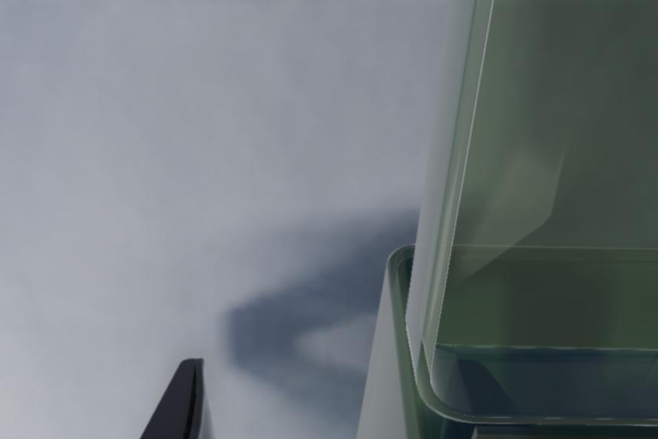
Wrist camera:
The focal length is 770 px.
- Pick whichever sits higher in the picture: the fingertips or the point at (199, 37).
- the point at (199, 37)
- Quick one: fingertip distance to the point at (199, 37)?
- about 5.5 centimetres
